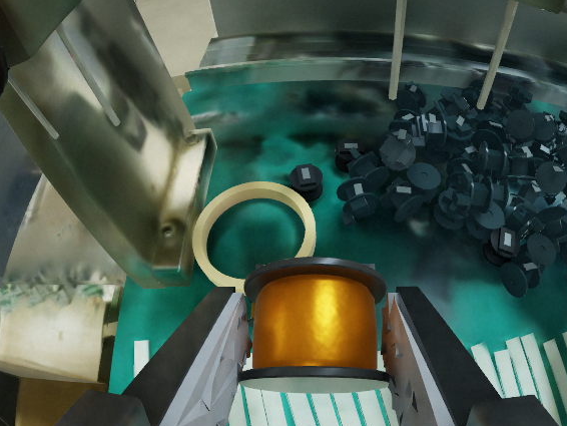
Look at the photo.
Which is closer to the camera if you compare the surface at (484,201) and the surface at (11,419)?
surface at (484,201)
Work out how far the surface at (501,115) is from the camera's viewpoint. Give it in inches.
12.9
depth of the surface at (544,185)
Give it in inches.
10.1
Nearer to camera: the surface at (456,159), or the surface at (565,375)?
surface at (565,375)
